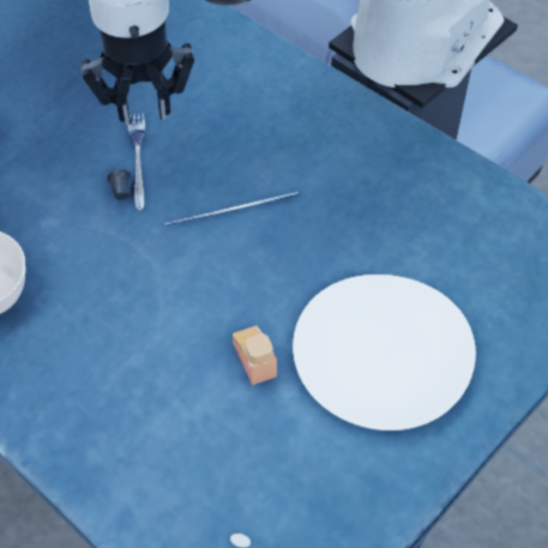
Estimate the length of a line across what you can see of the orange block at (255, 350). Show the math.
Actual size ≈ 6.5 cm
Edges: (246, 328), (266, 379)
Size in pixels = √((266 − 246)² + (379 − 328)²) = 55 px
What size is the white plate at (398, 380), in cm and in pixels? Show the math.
Actual size ≈ 20.5 cm
Edges: (295, 330), (472, 374)
Size in pixels = √((472 − 295)² + (374 − 330)²) = 182 px
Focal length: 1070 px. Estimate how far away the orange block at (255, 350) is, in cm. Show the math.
Distance from the camera = focal length × actual size ÷ size in pixels = 1070 × 6.5 ÷ 55 = 126.5 cm
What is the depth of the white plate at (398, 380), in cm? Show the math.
Distance from the camera = focal length × actual size ÷ size in pixels = 1070 × 20.5 ÷ 182 = 120.5 cm
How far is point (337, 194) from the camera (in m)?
1.370
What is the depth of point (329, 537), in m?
1.120
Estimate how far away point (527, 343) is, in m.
1.229
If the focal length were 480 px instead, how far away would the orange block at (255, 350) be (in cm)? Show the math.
Distance from the camera = focal length × actual size ÷ size in pixels = 480 × 6.5 ÷ 55 = 56.7 cm
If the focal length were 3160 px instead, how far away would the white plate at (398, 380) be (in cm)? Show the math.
Distance from the camera = focal length × actual size ÷ size in pixels = 3160 × 20.5 ÷ 182 = 355.9 cm
